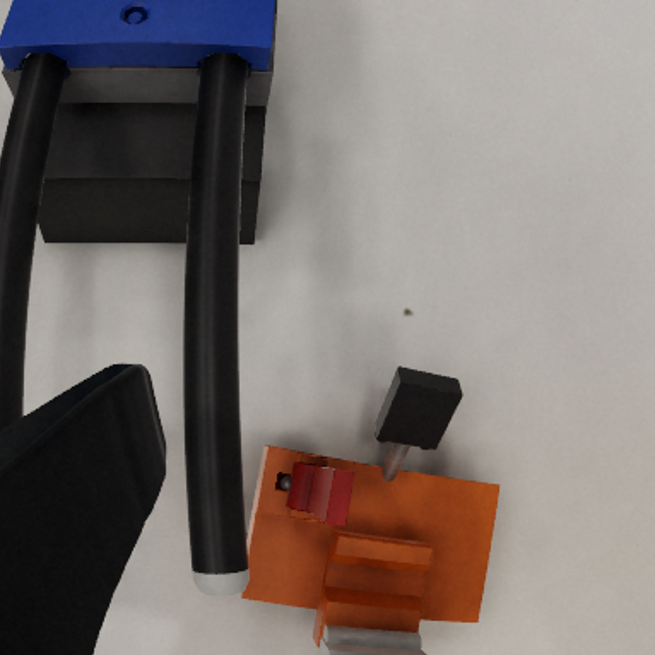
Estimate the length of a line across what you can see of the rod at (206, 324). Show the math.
Actual size ≈ 1.5 cm
Edge pixels: (183, 324), (239, 324)
Size in pixels = 239 − 183 = 56 px
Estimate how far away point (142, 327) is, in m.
0.221
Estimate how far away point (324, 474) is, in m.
0.175
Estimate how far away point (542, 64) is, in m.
0.316
